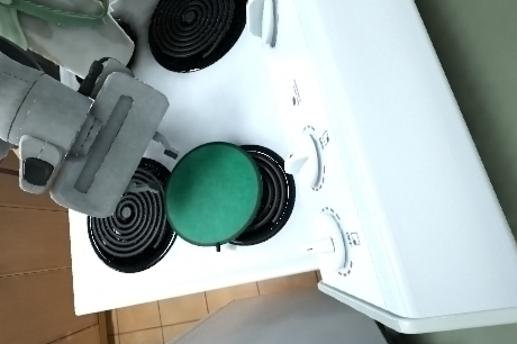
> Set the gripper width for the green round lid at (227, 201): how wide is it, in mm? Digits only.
197
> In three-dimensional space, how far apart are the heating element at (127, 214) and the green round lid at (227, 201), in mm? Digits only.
236
